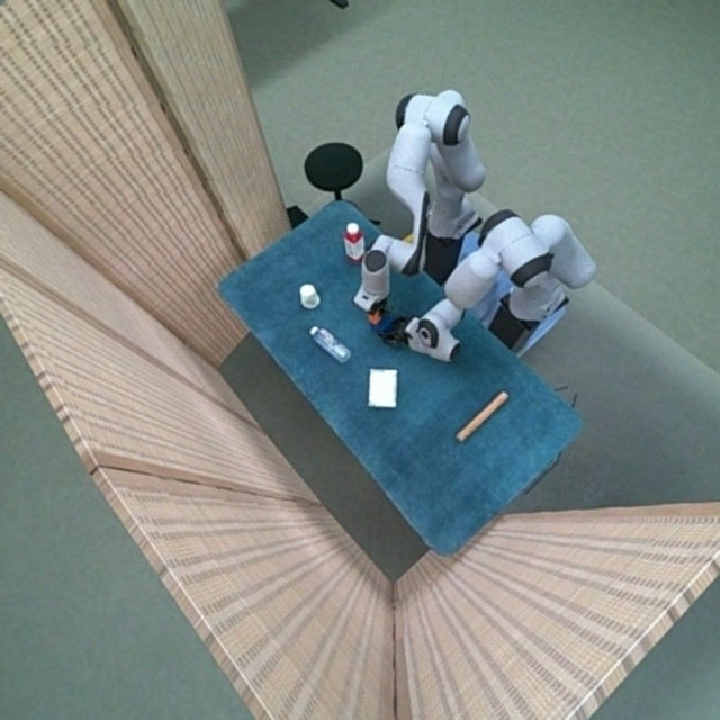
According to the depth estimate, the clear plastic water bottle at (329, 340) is one hundred fifty-nine centimetres from the camera.
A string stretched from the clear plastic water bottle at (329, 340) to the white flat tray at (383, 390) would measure twenty-eight centimetres.
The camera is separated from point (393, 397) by one hundred fifty-four centimetres.
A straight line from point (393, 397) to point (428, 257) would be seventy-seven centimetres long.
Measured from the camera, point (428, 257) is one hundred ninety-four centimetres away.
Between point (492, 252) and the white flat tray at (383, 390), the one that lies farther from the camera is the white flat tray at (383, 390).
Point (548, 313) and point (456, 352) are forty-seven centimetres apart.
